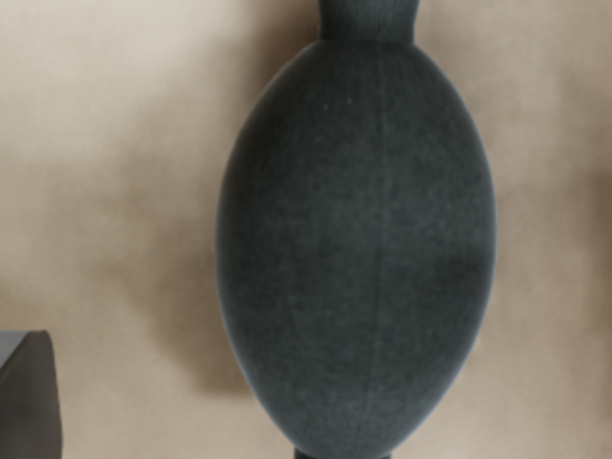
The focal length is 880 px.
depth of the black air blower seen at (340, 133) - 14.5 cm
measured depth of the spot at pixel (280, 80) - 15.7 cm
the spot at pixel (153, 111) observed depth - 19.1 cm
Distance (the black air blower seen at (340, 133), the spot at pixel (424, 450)) - 10.1 cm
the spot at pixel (175, 358) depth (from camera) - 20.7 cm
distance from the spot at pixel (175, 358) to the spot at pixel (137, 369) - 1.0 cm
the spot at pixel (513, 242) to the spot at pixel (68, 48) dist - 10.5 cm
